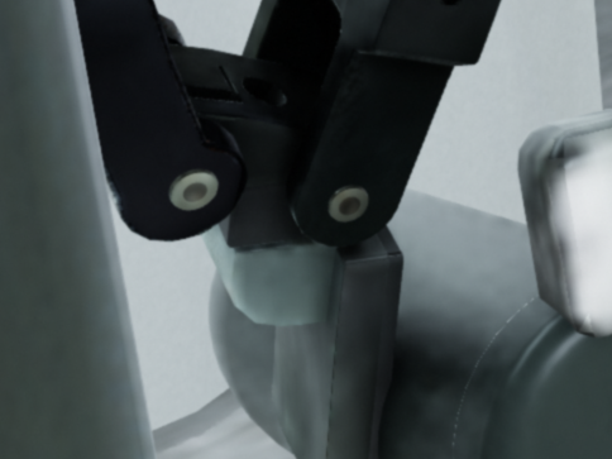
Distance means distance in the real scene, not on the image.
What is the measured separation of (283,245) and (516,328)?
30 millimetres

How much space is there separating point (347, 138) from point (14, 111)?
0.596ft

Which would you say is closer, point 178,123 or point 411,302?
point 178,123

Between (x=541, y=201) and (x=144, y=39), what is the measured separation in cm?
4.4

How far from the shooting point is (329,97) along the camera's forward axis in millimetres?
386

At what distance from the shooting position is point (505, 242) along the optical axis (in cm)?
41.9

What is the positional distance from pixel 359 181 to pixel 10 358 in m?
0.183

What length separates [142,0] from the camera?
0.368m

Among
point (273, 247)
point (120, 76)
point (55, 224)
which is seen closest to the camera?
point (55, 224)

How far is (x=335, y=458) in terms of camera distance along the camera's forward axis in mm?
417

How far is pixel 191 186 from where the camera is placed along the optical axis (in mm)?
383

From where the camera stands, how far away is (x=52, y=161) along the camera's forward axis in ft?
0.694

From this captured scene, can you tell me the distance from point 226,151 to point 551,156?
0.112 ft

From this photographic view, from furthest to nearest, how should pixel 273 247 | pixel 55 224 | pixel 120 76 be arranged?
pixel 273 247, pixel 120 76, pixel 55 224

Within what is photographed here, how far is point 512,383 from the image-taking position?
377 mm

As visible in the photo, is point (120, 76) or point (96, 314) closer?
point (96, 314)

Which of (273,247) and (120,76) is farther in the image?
(273,247)

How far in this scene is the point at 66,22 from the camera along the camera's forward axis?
0.213 m

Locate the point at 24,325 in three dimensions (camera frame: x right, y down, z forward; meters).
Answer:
(-0.016, 0.006, 0.212)

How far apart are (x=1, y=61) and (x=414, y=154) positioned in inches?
7.42

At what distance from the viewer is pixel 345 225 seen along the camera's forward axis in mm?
396

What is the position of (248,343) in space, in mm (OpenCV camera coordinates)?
(-7, 15, 473)

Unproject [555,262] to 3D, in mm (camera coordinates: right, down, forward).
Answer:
(26, 3, 376)
